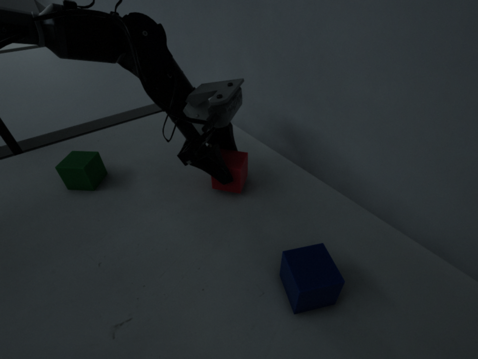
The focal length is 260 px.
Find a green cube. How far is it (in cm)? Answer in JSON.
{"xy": [73, 168], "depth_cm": 43.5}
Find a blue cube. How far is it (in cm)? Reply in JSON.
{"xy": [302, 280], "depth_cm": 27.2}
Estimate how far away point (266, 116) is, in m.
0.53
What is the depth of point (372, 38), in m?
0.31
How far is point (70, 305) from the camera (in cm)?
30.8
